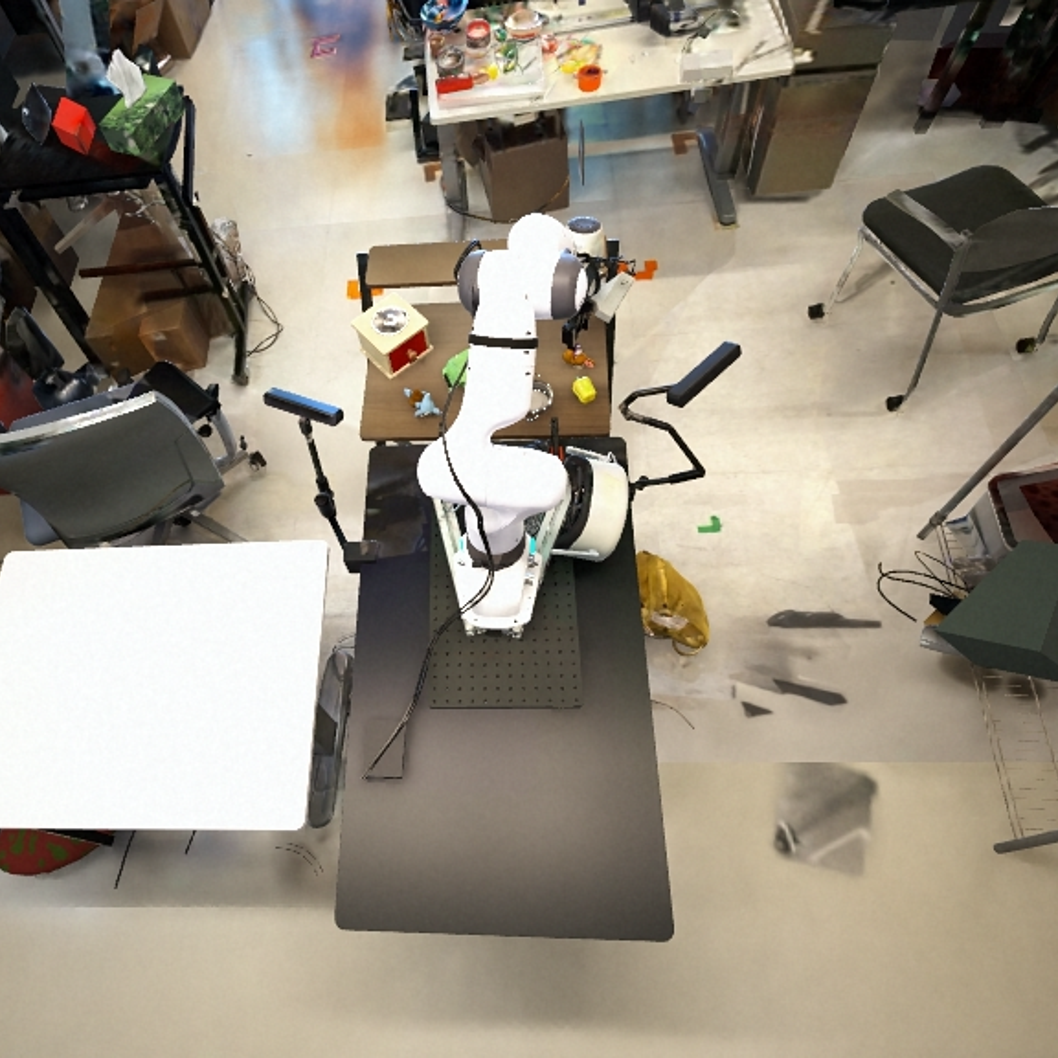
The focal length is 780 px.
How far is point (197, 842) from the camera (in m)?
2.256
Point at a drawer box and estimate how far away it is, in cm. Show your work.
Location: (416, 348)
Edges: (372, 306), (413, 363)
Span in the image = sqrt((413 - 372)^2 + (363 - 306)^2) = 70 px
Real span ≈ 18.1 cm
Depth = focal length * real span / span in the image = 780 * 18.1 / 70 = 201.7 cm
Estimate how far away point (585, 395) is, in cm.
192.5
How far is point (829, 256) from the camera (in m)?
2.978
